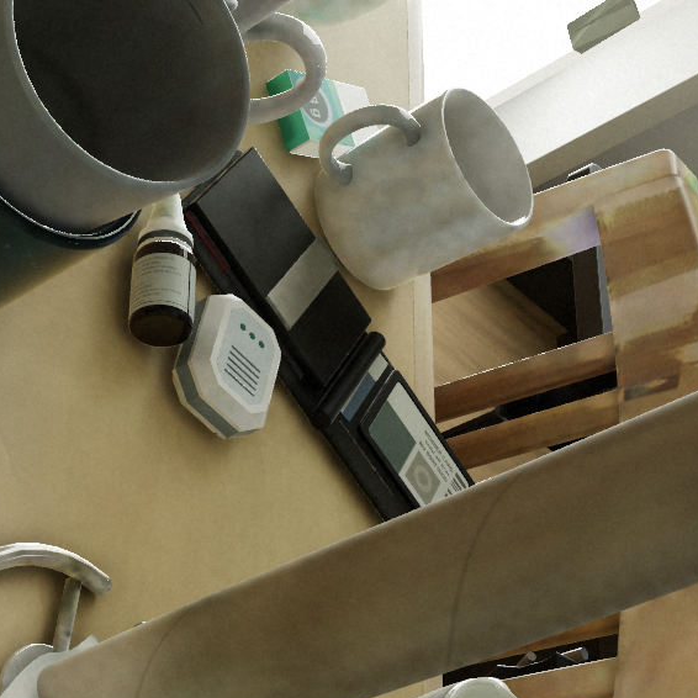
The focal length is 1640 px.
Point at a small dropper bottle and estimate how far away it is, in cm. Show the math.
Position in the image: (164, 315)
Endpoints: (159, 347), (166, 240)
Size in the image = √((166 − 159)² + (347 − 240)²) = 107 px
Actual size ≈ 4.4 cm
Depth = focal length × actual size / size in the image = 1640 × 4.4 / 107 = 67.4 cm
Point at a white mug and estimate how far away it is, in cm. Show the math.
Position in the image: (432, 189)
Endpoints: (320, 223), (512, 136)
Size in the image = √((512 − 320)² + (223 − 136)²) = 211 px
Actual size ≈ 10.8 cm
Depth = focal length × actual size / size in the image = 1640 × 10.8 / 211 = 83.9 cm
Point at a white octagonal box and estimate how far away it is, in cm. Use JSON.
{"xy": [210, 371], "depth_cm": 66.4}
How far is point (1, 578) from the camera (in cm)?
56.4
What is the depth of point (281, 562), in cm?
68.6
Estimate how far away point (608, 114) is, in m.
2.415
